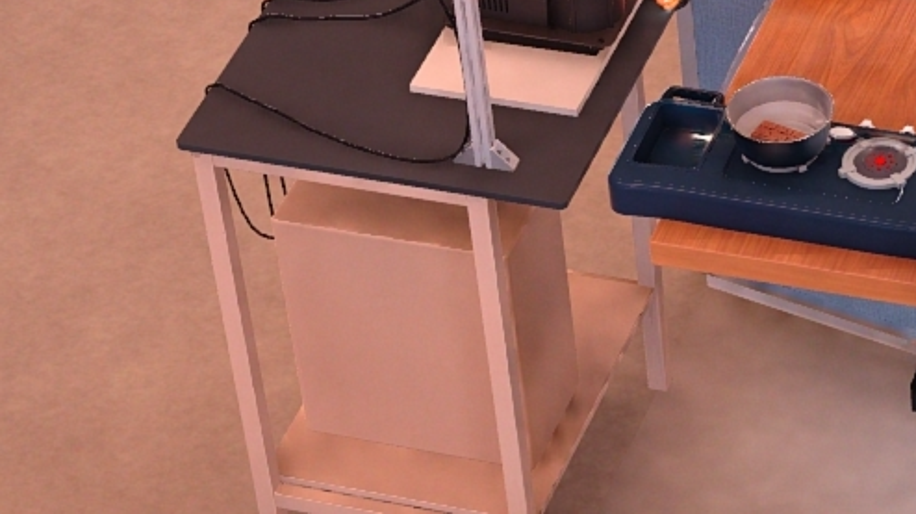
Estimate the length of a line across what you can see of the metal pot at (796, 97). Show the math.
Real size ≈ 11.0 cm
Edges: (729, 122), (830, 122)
Size in pixels = 830 - 729 = 101 px
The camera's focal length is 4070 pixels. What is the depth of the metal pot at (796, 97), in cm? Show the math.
Distance from the camera = focal length × real size / size in pixels = 4070 × 11.0 / 101 = 443.3 cm
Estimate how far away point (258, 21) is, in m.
4.759
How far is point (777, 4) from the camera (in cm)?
469.1
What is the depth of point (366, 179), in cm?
452.9
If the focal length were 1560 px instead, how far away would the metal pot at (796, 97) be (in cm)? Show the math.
Distance from the camera = focal length × real size / size in pixels = 1560 × 11.0 / 101 = 169.9 cm
